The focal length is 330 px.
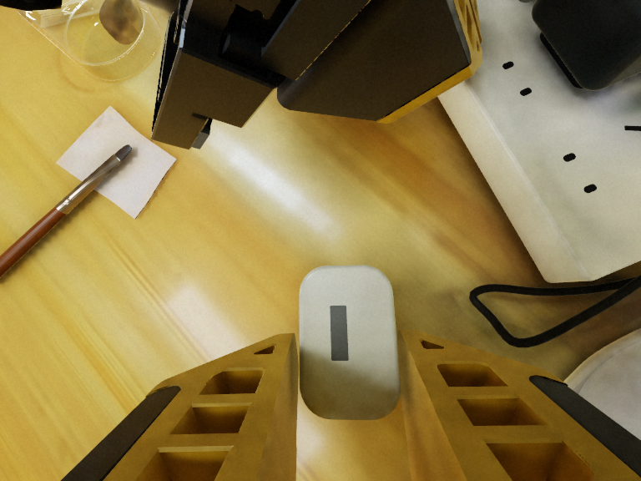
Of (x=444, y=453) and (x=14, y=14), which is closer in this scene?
(x=444, y=453)

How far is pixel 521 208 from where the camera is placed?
0.127m

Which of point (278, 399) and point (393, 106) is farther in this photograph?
point (393, 106)

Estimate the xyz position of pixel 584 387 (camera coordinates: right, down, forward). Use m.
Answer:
(0.095, 0.053, 0.118)

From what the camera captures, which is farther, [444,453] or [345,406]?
[345,406]

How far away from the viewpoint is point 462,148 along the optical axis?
152mm

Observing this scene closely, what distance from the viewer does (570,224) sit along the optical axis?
0.367 feet

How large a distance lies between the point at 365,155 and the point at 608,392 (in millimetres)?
126

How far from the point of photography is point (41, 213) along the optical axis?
6.77 inches

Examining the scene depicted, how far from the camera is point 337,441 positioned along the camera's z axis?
134mm

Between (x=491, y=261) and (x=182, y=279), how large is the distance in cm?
13.9

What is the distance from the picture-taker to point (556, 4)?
4.21 inches

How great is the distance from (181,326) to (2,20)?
0.735 feet

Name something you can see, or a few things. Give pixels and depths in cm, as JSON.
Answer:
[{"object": "brown handled brush", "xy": [27, 243], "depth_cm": 16.1}, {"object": "black cable", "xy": [624, 290], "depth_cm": 11.5}, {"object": "white power adapter", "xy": [335, 310], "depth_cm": 8.5}]

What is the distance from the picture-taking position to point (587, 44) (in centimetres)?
10.3

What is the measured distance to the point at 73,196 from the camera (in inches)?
6.39

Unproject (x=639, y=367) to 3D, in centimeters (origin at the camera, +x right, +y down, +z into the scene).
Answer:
(10.5, 4.2, 10.9)

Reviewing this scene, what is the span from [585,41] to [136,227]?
193mm
